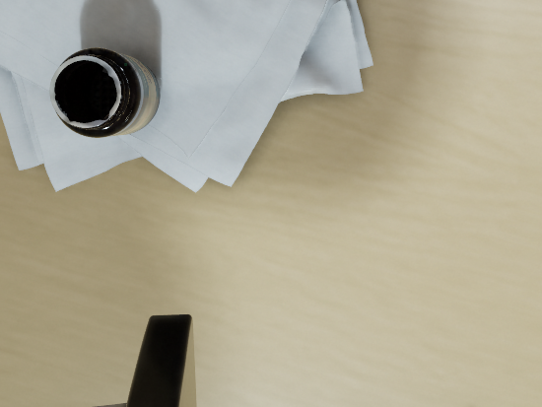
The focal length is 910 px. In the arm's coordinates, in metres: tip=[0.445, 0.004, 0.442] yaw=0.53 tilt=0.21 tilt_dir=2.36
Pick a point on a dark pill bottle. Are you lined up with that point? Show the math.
Dark pill bottle: at (98, 107)
Spot straight below the gripper: (346, 182)
Error right in the image ≈ -0.145 m
Error up in the image ≈ 0.044 m
Image right, in the arm's axes = (cos(yaw), sin(yaw)) = (cos(0.53), sin(0.53)) = (0.863, 0.506)
Image up, in the arm's axes = (-sin(yaw), cos(yaw)) = (-0.506, 0.863)
Move = error right × image right + error up × image up = -0.145 × (0.863, 0.506) + 0.044 × (-0.506, 0.863) = (-0.147, -0.035) m
Target = tip + move = (0.445, 0.004) + (-0.147, -0.035) = (0.298, -0.031) m
Distance to move = √((-0.147)² + (-0.035)²) = 0.151 m
Lined up (within 0.02 m)? 0.151 ≥ 0.02, so no
